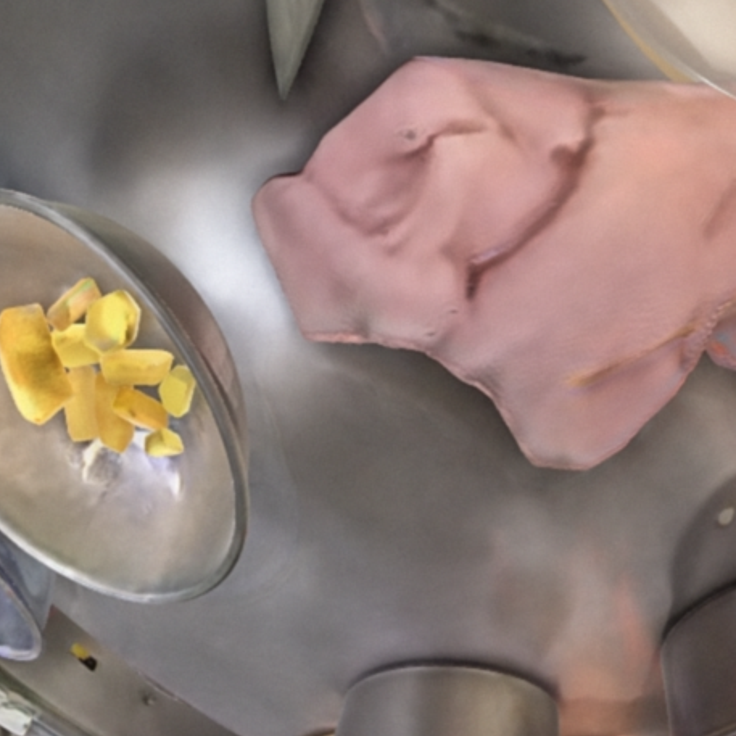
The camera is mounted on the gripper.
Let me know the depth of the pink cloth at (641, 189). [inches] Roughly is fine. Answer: ~4 inches
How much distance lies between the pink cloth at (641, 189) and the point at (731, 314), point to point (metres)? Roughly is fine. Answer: ~0.07 metres
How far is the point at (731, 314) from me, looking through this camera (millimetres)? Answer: ~130 millimetres
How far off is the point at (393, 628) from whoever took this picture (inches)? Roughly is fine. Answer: ~10 inches
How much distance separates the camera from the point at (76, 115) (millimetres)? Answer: ~162 millimetres
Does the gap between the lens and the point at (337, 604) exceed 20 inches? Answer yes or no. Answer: No
